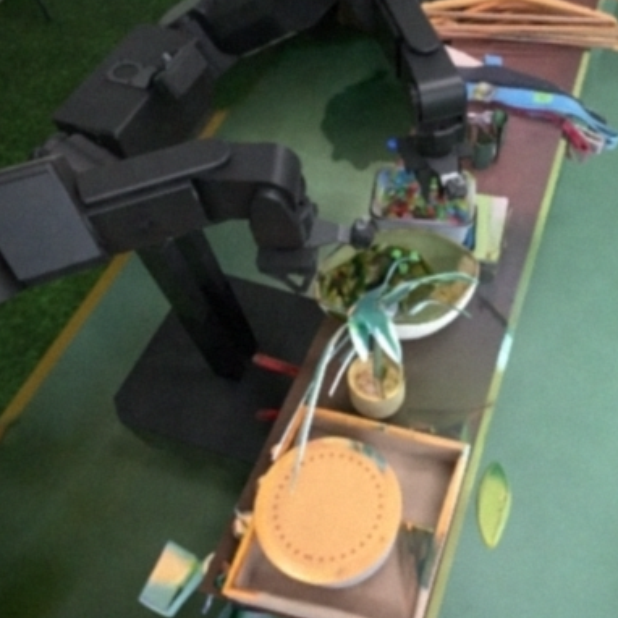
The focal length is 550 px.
**what is distance of the blue fabric belt at pixel (609, 143) to the camera
[A] 155.7 cm [B] 104.9 cm**
B

**the round box at pixel (342, 478) or the surface at (387, 20) nearer to camera
[A] the round box at pixel (342, 478) [B] the surface at (387, 20)**
A

**Which one is less deep in the scene, the potted plant at pixel (372, 397) or the surface at (529, 138)?
[A] the potted plant at pixel (372, 397) [B] the surface at (529, 138)**
A

**distance camera the surface at (473, 31)
[A] 58.3 cm [B] 122.9 cm**
B

**Give the depth of the surface at (277, 18) relative to the camera.
[A] 53.7 cm [B] 28.6 cm [C] 101.0 cm**
C

**Next, the distance between the blue fabric belt at pixel (609, 143) and the surface at (400, 526).
[A] 45.8 cm [B] 86.3 cm**
B

**Kindly provide the distance between the potted plant at pixel (372, 397) and the surface at (277, 18).
[A] 134.6 cm [B] 66.6 cm [C] 33.0 cm [D] 271.8 cm**
B

